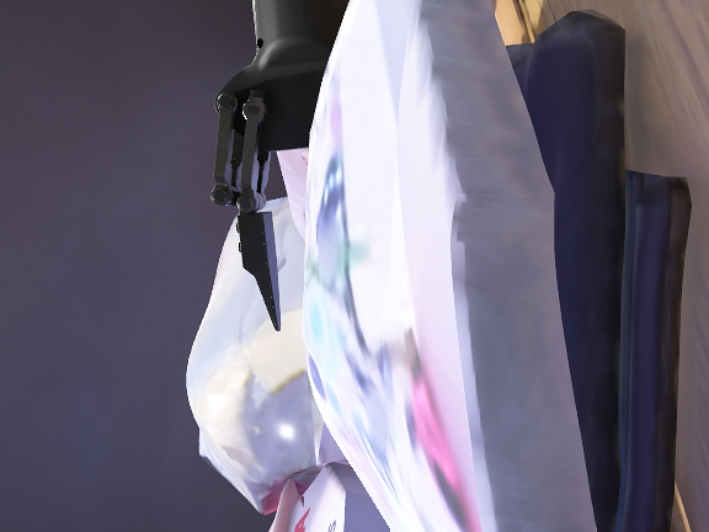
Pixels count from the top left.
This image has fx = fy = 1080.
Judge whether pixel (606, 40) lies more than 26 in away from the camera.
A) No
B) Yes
A)
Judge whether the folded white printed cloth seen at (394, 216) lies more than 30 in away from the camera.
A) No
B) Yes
A)
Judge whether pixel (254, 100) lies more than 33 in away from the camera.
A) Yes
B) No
B)
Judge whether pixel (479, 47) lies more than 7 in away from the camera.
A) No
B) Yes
B)
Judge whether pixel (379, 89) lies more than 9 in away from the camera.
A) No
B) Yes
B)
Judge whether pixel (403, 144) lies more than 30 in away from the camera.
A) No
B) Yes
A)
